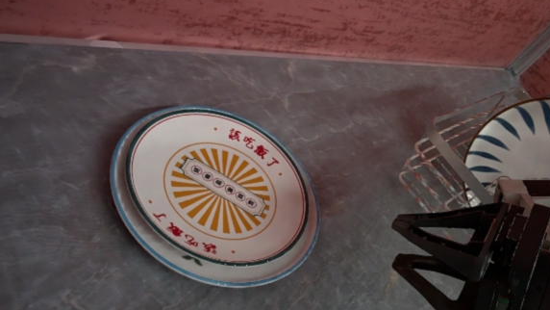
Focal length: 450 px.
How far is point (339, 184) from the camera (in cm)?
55.3
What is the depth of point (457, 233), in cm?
61.2
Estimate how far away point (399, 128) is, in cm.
69.4
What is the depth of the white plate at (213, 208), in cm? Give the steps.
True size ≈ 17.8 cm
Edges: (130, 144), (303, 231)
Apparent size = √((303 - 130)² + (231 - 144)²) = 194 px
Distance from the camera = focal length · true size / apparent size = 450 · 17.8 / 194 = 41.3 cm
